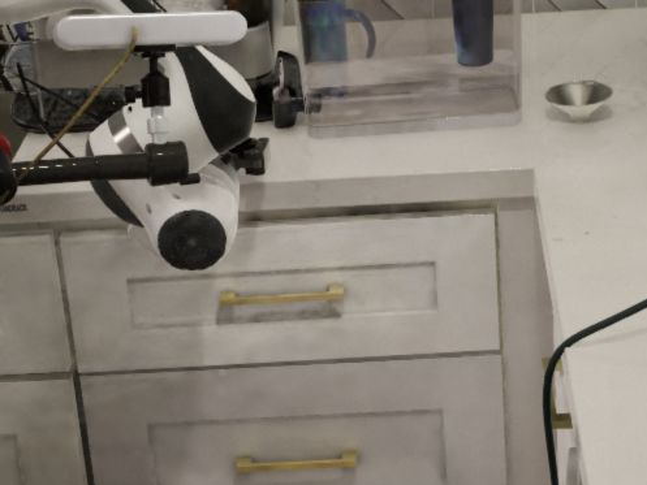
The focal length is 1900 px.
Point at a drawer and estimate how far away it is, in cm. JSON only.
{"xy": [134, 317], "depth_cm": 230.7}
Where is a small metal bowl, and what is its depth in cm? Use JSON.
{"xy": [583, 96], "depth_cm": 238.1}
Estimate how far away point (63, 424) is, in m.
2.368
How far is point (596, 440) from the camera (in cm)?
161.5
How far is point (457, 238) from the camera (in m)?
2.268
